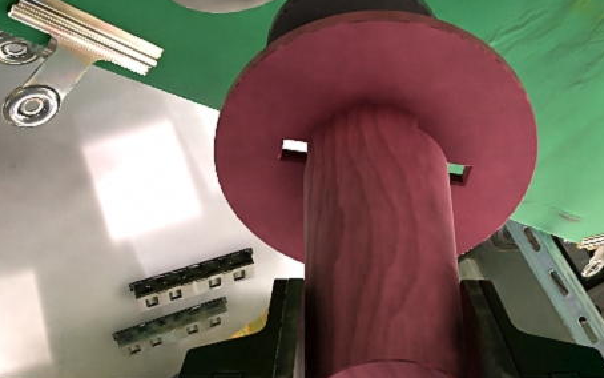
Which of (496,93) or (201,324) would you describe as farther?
(201,324)

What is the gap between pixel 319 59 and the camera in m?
0.18

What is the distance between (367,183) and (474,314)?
34 millimetres

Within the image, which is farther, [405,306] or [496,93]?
[496,93]

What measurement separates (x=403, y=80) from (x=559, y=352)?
0.07m

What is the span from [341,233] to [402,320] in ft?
0.08

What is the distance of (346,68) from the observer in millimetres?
179

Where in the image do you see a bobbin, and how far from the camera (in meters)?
(378, 242), 0.154 meters

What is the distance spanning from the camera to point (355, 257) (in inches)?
6.02

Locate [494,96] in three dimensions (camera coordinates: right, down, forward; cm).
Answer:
(3.9, -1.9, 18.2)

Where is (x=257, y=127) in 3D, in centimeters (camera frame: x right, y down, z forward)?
(-0.9, -1.3, 18.9)

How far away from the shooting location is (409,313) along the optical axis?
0.468 feet

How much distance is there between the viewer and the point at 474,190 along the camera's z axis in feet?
0.65

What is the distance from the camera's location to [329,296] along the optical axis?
15.0 centimetres

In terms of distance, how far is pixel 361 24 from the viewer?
0.565 ft

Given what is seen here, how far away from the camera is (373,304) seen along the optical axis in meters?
0.14

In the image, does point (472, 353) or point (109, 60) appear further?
point (109, 60)

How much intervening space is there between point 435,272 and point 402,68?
4.6cm
